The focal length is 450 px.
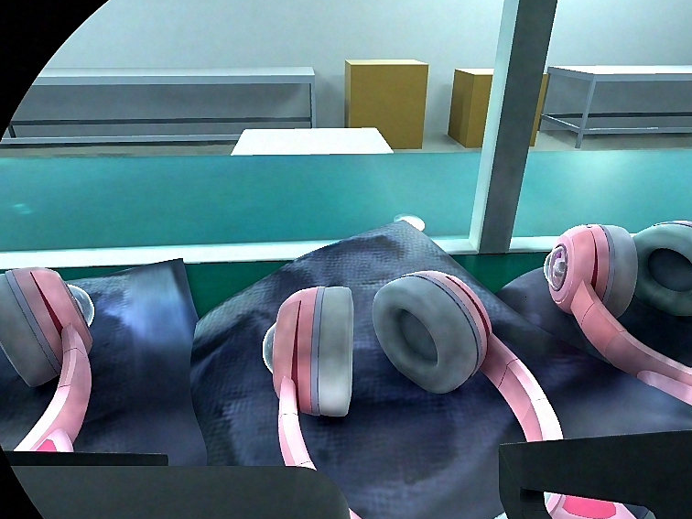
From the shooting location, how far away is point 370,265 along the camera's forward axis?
1.714ft

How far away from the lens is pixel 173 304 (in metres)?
0.452

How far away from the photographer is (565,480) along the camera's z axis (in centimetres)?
8.7

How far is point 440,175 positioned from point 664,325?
1.670 ft

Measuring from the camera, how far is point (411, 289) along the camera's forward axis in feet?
1.035

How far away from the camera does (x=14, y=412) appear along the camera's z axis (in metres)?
0.324

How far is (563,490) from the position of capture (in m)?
0.087

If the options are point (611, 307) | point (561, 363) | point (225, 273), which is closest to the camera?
point (561, 363)

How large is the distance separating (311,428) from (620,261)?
0.291 m

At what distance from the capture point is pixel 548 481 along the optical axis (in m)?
0.093

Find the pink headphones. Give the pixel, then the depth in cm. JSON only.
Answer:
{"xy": [416, 308], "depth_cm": 31.3}

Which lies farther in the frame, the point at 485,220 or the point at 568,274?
the point at 485,220

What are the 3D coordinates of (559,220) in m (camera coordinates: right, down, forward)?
(0.317, -0.058, 0.668)

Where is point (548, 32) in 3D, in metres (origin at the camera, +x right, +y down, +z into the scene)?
(0.205, -0.230, 0.456)

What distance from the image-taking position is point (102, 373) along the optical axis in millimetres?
359

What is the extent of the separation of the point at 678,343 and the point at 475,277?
0.637ft

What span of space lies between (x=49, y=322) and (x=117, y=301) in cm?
13.7

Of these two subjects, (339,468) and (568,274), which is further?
(568,274)
